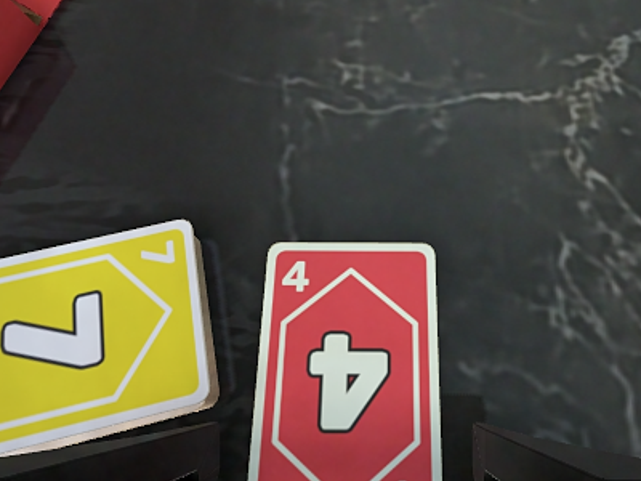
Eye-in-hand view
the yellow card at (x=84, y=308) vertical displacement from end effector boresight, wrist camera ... Up by 1.5 inches
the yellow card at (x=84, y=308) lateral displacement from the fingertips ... Left by 3.1 inches
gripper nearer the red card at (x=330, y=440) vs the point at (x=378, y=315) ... The red card at (x=330, y=440)
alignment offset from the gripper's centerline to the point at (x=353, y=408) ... Right by 0.1 inches, up by 0.3 inches
